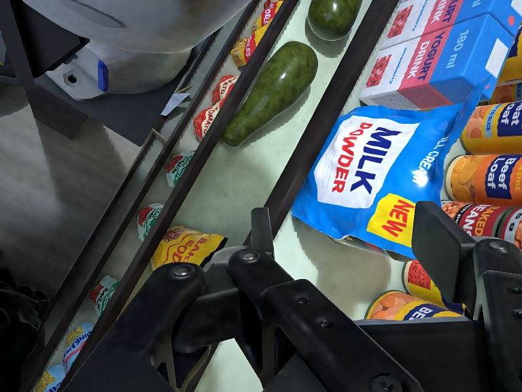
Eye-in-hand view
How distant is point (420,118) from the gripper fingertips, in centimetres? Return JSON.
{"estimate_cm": 19.6}
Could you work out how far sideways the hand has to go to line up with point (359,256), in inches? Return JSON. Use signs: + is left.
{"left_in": -2.7}
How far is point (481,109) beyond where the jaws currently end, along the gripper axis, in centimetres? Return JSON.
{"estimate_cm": 28.5}
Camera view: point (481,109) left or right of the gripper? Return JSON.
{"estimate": "right"}
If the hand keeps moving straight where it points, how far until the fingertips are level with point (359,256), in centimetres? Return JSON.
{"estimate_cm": 21.2}
